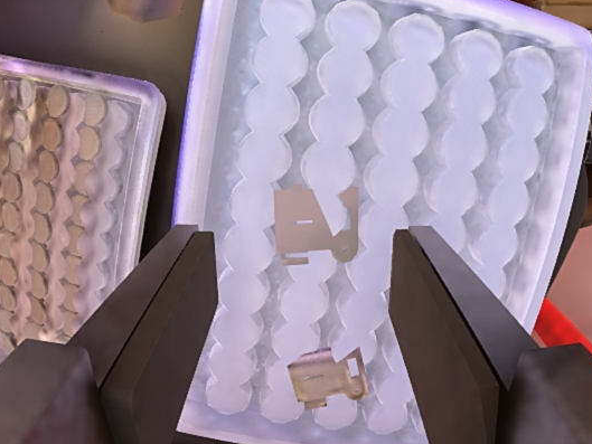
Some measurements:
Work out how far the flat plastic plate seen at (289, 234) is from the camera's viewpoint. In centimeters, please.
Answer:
10.4 centimeters.
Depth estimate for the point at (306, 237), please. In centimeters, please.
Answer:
10.5 centimeters.
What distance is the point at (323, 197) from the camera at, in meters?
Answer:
0.103 meters.
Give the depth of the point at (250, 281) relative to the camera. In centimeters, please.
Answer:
10.8 centimeters.
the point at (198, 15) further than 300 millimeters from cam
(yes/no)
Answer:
No.
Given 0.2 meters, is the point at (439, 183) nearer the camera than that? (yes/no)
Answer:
Yes.
